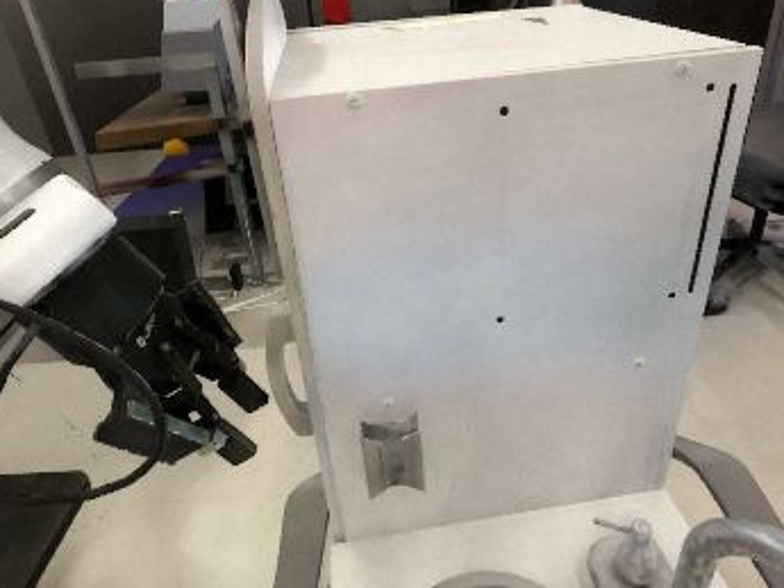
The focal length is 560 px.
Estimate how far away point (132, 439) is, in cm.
32.1
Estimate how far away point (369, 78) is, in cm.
32.9
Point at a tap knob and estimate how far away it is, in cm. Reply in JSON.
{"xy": [630, 552], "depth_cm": 40.5}
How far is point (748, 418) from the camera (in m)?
1.652
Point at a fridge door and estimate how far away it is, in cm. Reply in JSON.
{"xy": [285, 328], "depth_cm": 40.4}
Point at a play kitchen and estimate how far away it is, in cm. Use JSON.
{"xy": [478, 182], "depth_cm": 34.1}
